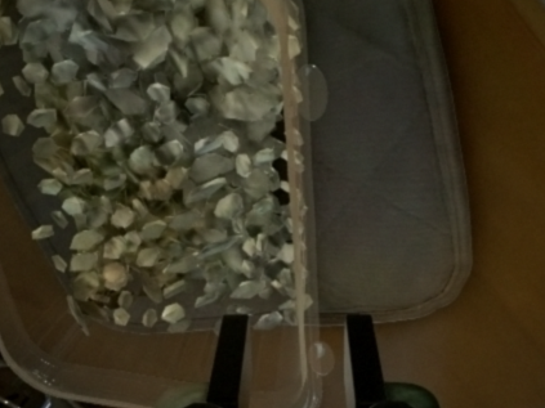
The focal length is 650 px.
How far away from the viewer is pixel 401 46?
23.1 cm

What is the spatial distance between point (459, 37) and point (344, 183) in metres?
0.072

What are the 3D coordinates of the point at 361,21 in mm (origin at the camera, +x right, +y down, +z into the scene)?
(32, -65, 229)

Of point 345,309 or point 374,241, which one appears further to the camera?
point 345,309

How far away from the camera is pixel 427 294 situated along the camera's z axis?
283 mm

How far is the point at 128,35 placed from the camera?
0.218 m

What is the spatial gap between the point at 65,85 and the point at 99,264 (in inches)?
3.21

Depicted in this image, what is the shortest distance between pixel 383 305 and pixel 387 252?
0.031m

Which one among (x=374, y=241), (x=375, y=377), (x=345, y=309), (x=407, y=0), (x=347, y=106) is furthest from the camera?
(x=345, y=309)

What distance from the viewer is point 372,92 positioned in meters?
0.241

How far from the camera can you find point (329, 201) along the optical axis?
0.270 meters

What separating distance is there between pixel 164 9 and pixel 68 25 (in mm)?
35

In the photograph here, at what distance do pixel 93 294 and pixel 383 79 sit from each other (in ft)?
0.507

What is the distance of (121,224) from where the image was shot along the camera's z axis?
26.0cm

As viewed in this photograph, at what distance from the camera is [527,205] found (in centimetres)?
26.0

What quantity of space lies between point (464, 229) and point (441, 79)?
6.6 centimetres

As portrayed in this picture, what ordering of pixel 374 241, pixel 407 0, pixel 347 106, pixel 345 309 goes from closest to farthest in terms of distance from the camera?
pixel 407 0 < pixel 347 106 < pixel 374 241 < pixel 345 309

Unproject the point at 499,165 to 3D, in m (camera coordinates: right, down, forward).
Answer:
(0.091, -0.015, 0.254)

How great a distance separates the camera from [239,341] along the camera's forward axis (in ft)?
0.535

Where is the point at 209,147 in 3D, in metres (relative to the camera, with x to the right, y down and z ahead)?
(-0.023, -0.021, 0.238)

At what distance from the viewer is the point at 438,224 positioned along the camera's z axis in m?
0.264

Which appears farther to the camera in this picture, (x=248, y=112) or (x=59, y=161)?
(x=59, y=161)

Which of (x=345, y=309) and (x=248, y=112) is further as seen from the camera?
(x=345, y=309)
